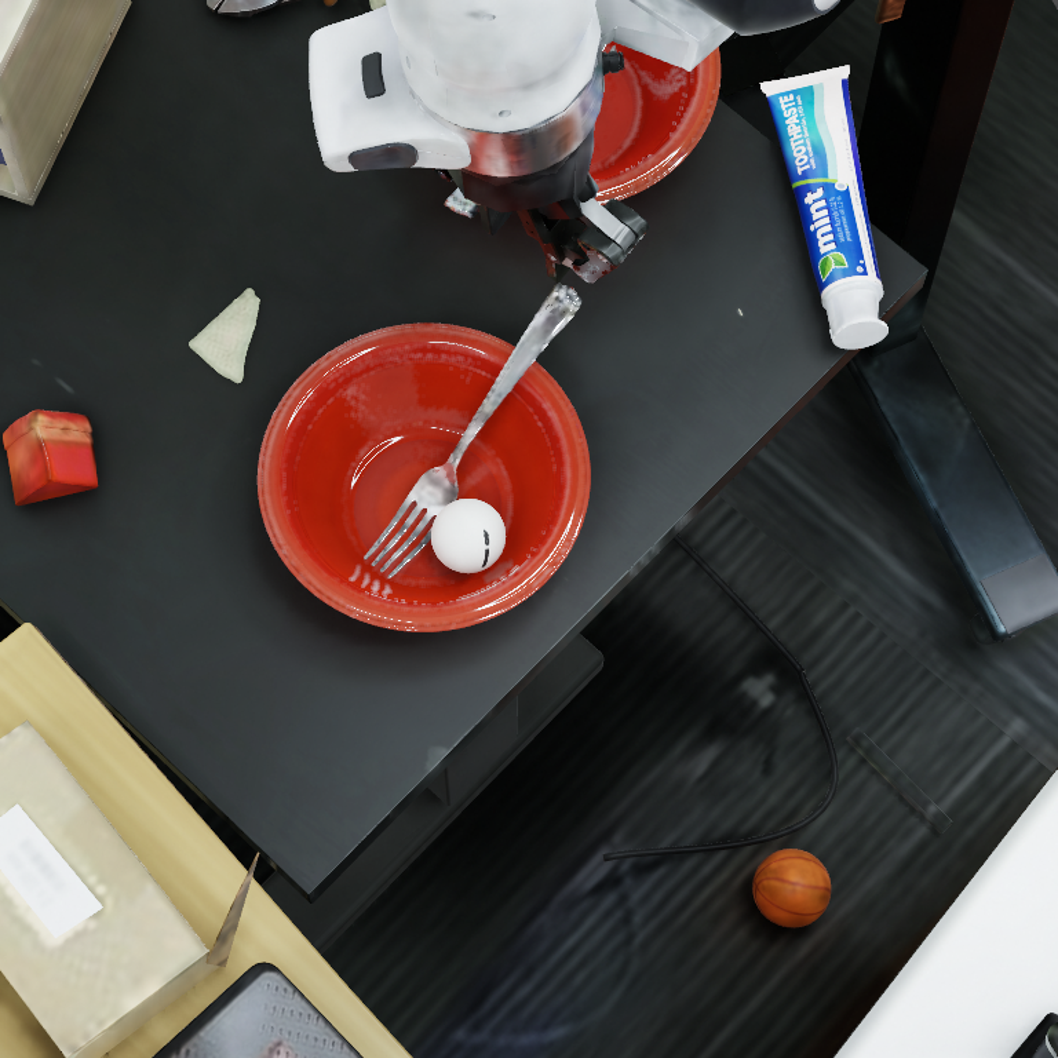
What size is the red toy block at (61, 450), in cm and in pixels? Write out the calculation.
True span ≈ 4.7 cm
Edges: (8, 461), (93, 444)
Span in the image = √((93 - 8)² + (461 - 444)²) = 87 px
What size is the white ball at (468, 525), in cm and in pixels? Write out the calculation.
True span ≈ 3.9 cm
Edges: (468, 498), (468, 572)
Span in the image = 572 - 498 = 74 px
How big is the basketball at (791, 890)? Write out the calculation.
True span ≈ 6.1 cm
Edges: (791, 848), (791, 927)
Span in the image = 927 - 848 = 79 px
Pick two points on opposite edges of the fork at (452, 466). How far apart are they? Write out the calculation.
True span ≈ 18.3 cm
Edges: (380, 571), (575, 291)
Span in the image = √((575 - 380)² + (571 - 291)²) = 341 px
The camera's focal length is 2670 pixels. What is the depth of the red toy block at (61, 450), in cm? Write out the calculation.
Distance from the camera = focal length × true span / span in the image = 2670 × 4.7 / 87 = 144.2 cm
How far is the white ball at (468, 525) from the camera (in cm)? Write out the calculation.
Distance from the camera = focal length × true span / span in the image = 2670 × 3.9 / 74 = 140.7 cm
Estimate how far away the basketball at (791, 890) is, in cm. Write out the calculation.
Distance from the camera = focal length × true span / span in the image = 2670 × 6.1 / 79 = 206.2 cm
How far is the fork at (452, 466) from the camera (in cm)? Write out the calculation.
Distance from the camera = focal length × true span / span in the image = 2670 × 18.3 / 341 = 143.3 cm
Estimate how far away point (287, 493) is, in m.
1.410
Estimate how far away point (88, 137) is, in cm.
153.9
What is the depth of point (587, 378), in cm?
148.7
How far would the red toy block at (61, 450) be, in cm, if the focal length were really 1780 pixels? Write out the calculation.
Distance from the camera = focal length × true span / span in the image = 1780 × 4.7 / 87 = 96.2 cm
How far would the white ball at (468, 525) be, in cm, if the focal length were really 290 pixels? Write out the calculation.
Distance from the camera = focal length × true span / span in the image = 290 × 3.9 / 74 = 15.3 cm
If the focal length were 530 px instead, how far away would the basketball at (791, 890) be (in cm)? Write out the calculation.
Distance from the camera = focal length × true span / span in the image = 530 × 6.1 / 79 = 40.9 cm
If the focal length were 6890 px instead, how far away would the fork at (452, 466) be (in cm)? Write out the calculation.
Distance from the camera = focal length × true span / span in the image = 6890 × 18.3 / 341 = 369.8 cm
